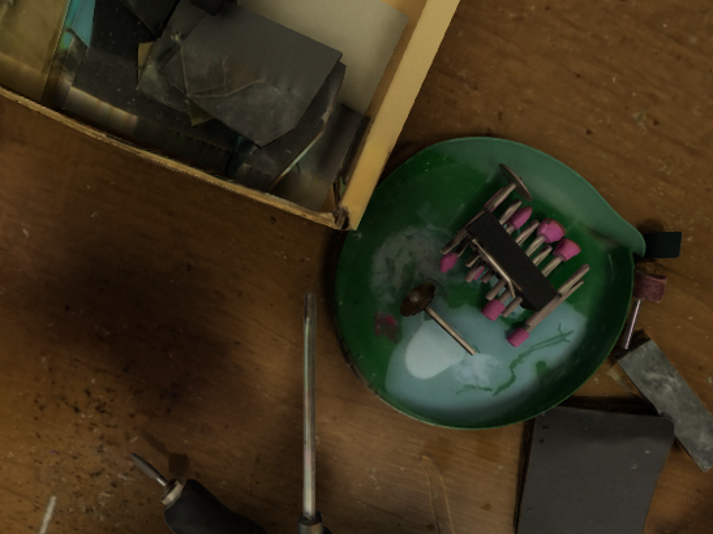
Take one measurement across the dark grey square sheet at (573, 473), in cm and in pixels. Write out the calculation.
Actual size ≈ 6.3 cm
Edge pixels: (522, 468), (656, 483)
Apparent size = √((656 − 522)² + (483 − 468)²) = 135 px
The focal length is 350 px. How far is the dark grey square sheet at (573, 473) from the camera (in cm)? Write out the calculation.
Depth = focal length × actual size / apparent size = 350 × 6.3 / 135 = 16.3 cm
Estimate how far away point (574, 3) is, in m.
0.146
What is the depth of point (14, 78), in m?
0.138
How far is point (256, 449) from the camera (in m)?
0.175
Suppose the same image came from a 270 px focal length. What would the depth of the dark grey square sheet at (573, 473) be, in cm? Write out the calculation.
Depth = focal length × actual size / apparent size = 270 × 6.3 / 135 = 12.6 cm
